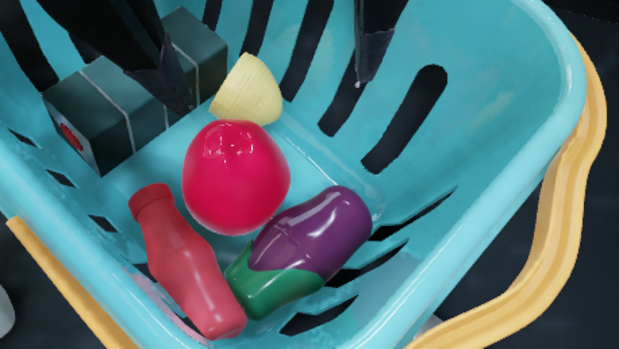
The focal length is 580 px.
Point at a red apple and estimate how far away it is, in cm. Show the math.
Pixel: (226, 152)
Endpoints: (193, 216), (271, 138)
Size in pixels = sqrt((271 - 193)**2 + (216 - 138)**2) = 110 px
Real size ~ 5.1 cm
Depth = focal length * real size / size in pixels = 580 * 5.1 / 110 = 26.9 cm
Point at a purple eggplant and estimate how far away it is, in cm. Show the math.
Pixel: (257, 286)
Endpoints: (279, 214), (321, 287)
Size in pixels = sqrt((321 - 279)**2 + (287 - 214)**2) = 84 px
Real size ~ 3.8 cm
Depth = focal length * real size / size in pixels = 580 * 3.8 / 84 = 26.2 cm
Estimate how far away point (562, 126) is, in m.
0.18
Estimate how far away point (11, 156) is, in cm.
15.2
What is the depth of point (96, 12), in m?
0.17
